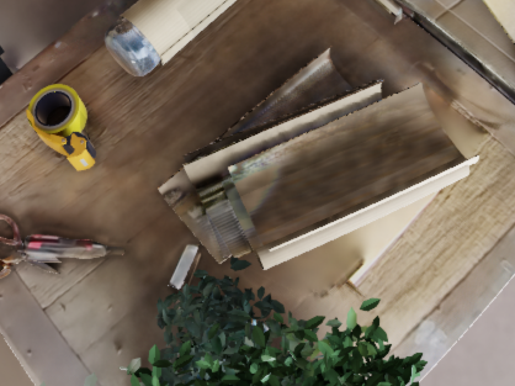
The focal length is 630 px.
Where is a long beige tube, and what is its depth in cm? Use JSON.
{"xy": [165, 32], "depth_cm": 114.9}
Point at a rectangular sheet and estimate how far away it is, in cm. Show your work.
Location: (408, 151)
Edge pixels: (246, 210), (440, 125)
Apparent span = √((440 − 246)² + (210 − 125)²) = 212 px
True span ≈ 38.9 cm
Distance = focal length × true span / apparent span = 630 × 38.9 / 212 = 115.6 cm
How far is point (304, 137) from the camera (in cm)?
109.6
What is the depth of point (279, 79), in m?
1.201
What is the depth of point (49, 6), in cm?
217.5
